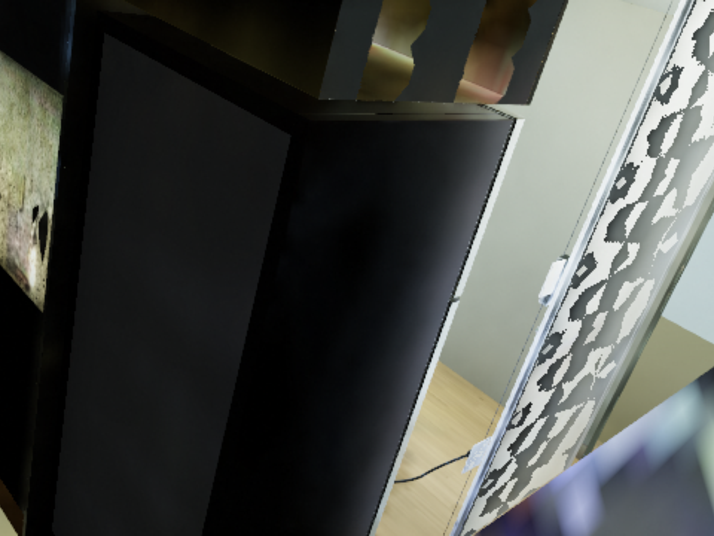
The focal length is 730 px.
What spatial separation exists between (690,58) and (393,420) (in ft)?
4.543

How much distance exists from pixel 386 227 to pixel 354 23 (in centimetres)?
50.2

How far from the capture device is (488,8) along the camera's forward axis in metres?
1.685

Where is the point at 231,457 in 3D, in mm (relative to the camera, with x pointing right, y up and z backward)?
(-269, -406, -1560)

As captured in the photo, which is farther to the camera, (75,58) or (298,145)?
(75,58)

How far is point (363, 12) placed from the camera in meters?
1.165

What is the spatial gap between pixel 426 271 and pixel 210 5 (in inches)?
30.94

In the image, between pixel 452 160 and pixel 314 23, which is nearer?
pixel 314 23

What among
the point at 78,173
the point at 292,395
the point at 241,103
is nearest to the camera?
the point at 241,103

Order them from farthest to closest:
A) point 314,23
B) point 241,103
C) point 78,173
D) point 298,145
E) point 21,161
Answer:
1. point 21,161
2. point 78,173
3. point 241,103
4. point 298,145
5. point 314,23

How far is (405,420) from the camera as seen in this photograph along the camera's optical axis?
2083 mm

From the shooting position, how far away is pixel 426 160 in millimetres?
1548

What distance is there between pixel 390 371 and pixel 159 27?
0.999 m

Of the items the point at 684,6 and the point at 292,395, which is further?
the point at 684,6

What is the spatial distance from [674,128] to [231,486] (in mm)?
1781

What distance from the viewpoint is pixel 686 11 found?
2.019 m

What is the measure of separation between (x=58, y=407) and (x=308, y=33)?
146.7 cm

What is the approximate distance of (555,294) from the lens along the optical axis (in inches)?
93.26

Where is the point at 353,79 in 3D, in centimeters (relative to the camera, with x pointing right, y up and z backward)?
(-0.6, 31.4, -122.2)

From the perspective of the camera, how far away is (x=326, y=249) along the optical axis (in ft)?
4.749

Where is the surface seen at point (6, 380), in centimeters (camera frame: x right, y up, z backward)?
(-111.2, -35.7, -229.1)

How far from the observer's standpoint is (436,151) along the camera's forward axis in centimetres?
156.0

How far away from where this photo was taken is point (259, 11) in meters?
1.251
